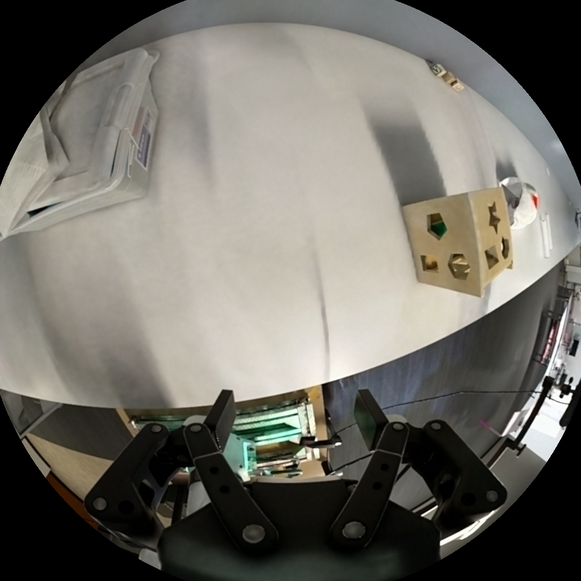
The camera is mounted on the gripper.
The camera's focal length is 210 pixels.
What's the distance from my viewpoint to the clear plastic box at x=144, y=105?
~0.151 m.
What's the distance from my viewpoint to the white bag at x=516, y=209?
~0.318 m.
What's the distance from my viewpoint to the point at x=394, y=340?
~0.353 m.
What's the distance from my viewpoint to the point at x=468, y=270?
~0.269 m.
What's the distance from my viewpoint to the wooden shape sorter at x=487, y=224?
~0.189 m.
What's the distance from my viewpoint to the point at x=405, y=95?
~0.270 m.
